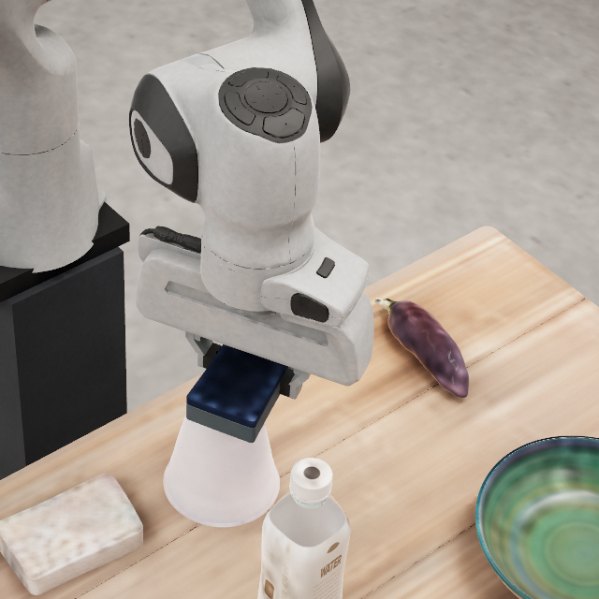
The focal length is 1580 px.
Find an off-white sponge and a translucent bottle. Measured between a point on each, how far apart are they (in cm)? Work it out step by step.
Off-white sponge: at (106, 515), depth: about 138.2 cm
Translucent bottle: at (308, 560), depth: about 119.6 cm
Difference across the image: about 17.6 cm
Depth difference = 138.2 - 119.6 = 18.6 cm
Distance = sqrt(difference across the image^2 + depth difference^2) = sqrt(17.6^2 + 18.6^2) = 25.6 cm
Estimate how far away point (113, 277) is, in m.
1.696
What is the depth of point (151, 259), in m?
1.275
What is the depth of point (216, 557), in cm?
138.7
